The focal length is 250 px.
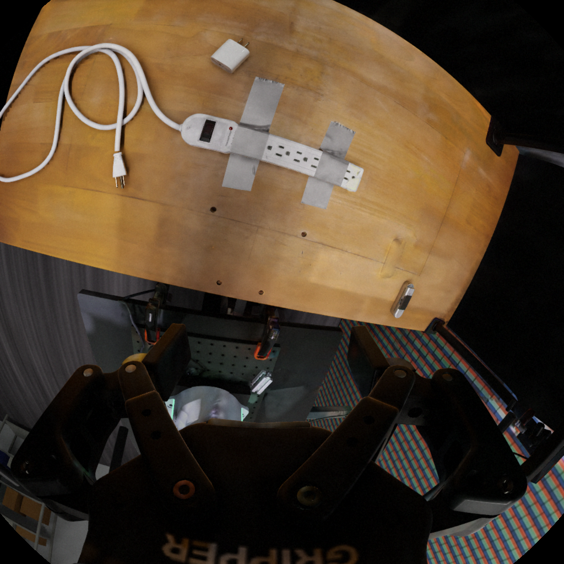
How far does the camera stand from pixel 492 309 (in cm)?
51.1

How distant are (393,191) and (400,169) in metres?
0.04

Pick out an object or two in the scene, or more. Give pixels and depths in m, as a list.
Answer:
- white power strip (223, 129): 0.304 m
- white adapter (226, 60): 0.255 m

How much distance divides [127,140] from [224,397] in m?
0.50

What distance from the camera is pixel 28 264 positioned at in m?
0.96

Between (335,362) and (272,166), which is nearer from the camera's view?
(272,166)

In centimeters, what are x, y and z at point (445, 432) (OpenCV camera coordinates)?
(6.3, 5.8, 7.0)

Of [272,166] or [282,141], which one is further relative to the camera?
[272,166]

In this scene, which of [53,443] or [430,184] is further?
[430,184]

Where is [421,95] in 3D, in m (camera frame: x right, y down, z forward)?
(0.266, -0.357, 0.333)

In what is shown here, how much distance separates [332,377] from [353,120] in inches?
54.17

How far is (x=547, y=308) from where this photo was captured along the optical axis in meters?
0.35

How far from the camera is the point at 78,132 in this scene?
0.27m

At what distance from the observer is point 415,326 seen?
0.59 meters

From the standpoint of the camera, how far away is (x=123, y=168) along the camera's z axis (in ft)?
1.00

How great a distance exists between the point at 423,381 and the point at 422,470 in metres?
0.97

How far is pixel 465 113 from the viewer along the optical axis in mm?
354

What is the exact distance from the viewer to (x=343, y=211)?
16.62 inches
